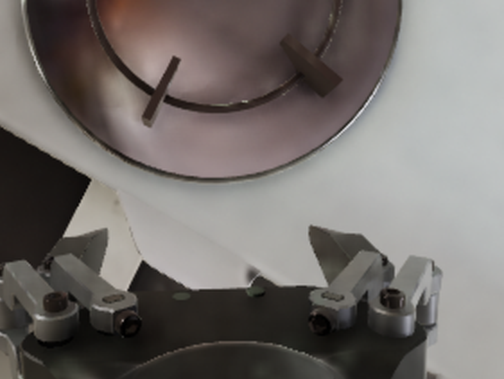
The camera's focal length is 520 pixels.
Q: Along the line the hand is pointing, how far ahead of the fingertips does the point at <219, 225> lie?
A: 7.4cm along the approach axis.
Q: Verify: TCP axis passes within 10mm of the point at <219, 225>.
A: Nope
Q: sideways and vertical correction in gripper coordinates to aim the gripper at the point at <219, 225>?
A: Move the gripper 0.9cm right and 2.2cm down.
